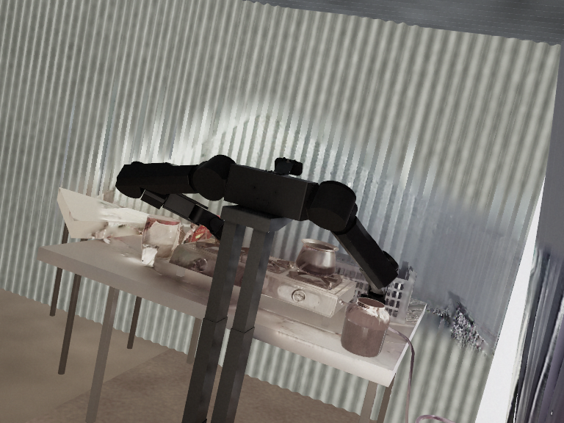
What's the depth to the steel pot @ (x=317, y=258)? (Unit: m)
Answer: 2.1
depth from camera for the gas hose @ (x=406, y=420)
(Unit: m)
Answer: 2.0
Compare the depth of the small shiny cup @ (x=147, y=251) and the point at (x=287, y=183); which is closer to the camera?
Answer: point at (x=287, y=183)
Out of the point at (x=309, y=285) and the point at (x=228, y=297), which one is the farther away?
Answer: point at (x=309, y=285)
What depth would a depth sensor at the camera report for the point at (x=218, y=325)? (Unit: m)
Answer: 1.5
